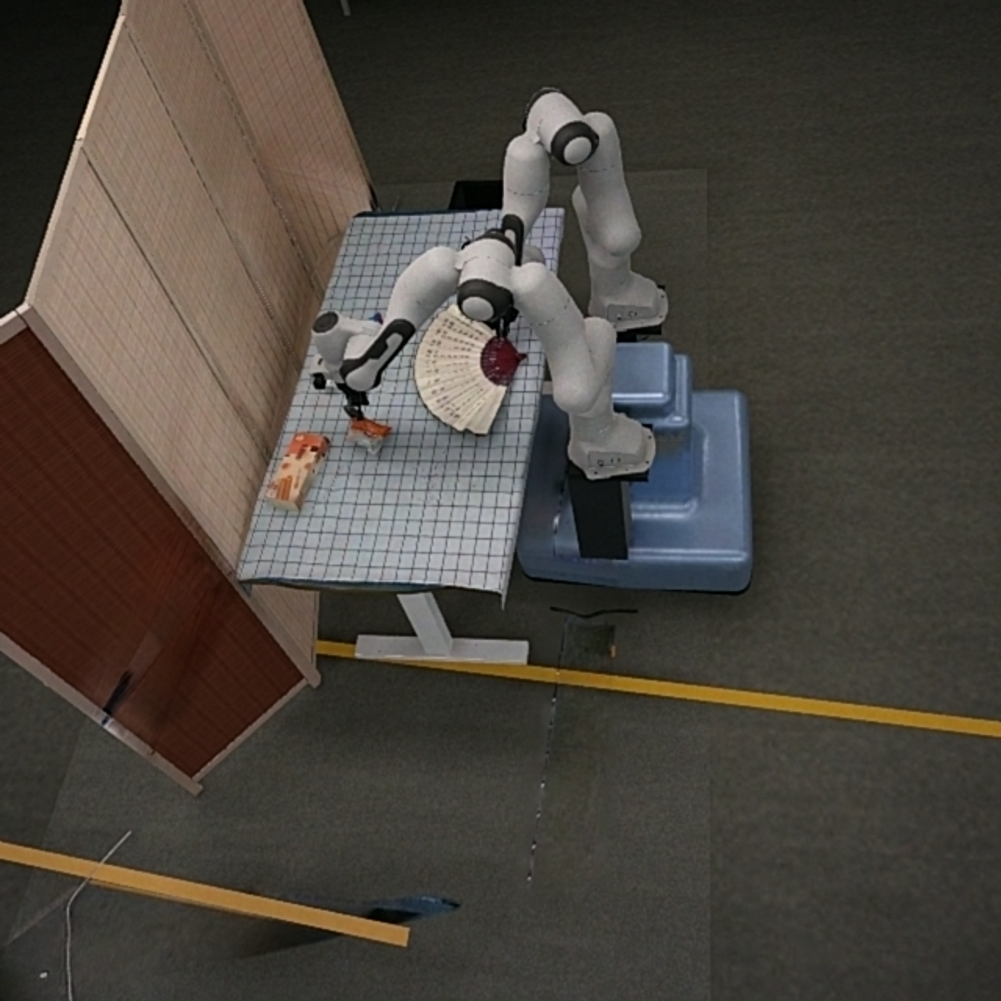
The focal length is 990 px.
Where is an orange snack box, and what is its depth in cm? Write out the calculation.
Pixel: (291, 496)
Endpoints: (281, 508), (313, 435)
Size in pixels = sqrt((313 - 281)^2 + (508 - 435)^2) = 80 px
Actual size ≈ 22.2 cm
Distance from the camera = focal length * actual size / size in pixels = 990 * 22.2 / 80 = 274.7 cm
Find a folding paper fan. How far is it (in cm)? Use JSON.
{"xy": [460, 409], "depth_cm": 269.8}
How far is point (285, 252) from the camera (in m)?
3.386
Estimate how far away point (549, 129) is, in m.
2.236
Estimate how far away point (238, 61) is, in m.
3.006
